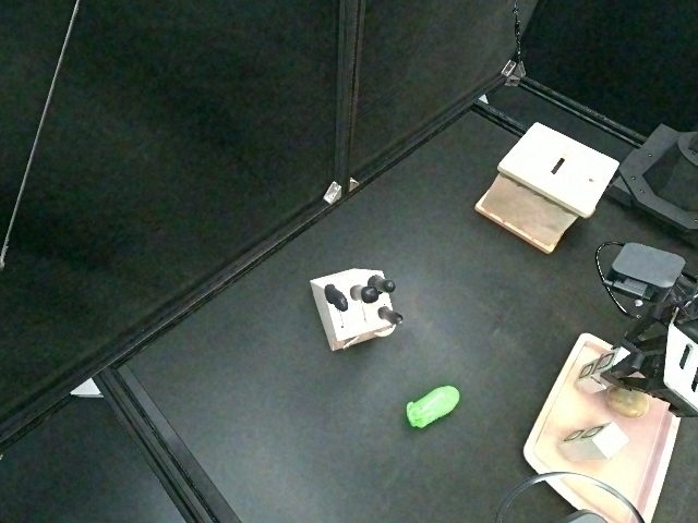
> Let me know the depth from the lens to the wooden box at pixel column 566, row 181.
Close to 0.527m.
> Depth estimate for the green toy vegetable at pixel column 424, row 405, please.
Estimated at 0.422m.
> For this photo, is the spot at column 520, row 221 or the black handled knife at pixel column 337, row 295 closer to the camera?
The black handled knife at pixel column 337, row 295 is closest.
